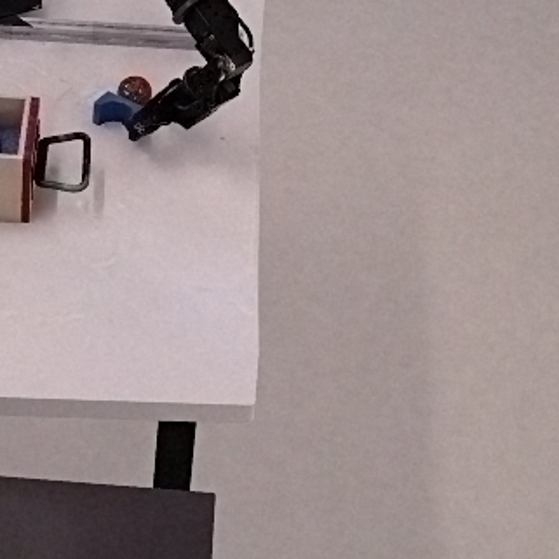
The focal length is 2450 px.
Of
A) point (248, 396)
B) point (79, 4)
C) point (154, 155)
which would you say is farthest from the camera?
point (79, 4)

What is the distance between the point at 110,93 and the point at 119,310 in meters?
0.342

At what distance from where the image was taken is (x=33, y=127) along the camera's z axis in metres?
2.631

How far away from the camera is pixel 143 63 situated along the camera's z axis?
113.80 inches

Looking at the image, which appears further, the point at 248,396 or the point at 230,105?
the point at 230,105

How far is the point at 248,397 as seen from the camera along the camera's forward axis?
247.0cm

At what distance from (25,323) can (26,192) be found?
16.7cm

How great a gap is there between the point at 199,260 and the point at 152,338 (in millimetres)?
138

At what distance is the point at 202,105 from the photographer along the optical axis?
2671mm

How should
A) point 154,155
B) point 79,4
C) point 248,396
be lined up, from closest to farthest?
point 248,396
point 154,155
point 79,4

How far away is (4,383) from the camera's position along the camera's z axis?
245.3 cm

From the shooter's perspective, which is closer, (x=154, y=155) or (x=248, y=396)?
(x=248, y=396)

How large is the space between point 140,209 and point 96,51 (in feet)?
0.984

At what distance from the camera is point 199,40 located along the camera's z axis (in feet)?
8.718

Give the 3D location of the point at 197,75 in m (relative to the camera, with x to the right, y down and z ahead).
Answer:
(-0.089, -0.222, 2.669)

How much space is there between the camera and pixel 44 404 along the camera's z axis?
2.448 m

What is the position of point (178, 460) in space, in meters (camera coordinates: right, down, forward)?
(-0.107, 0.191, 2.599)

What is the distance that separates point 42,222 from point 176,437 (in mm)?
282

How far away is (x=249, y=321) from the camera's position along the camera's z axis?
2558 mm

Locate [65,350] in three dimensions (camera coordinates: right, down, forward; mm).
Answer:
(-218, 73, 2498)

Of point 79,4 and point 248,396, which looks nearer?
point 248,396

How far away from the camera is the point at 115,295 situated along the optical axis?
101.21 inches

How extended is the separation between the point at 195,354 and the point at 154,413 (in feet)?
0.281
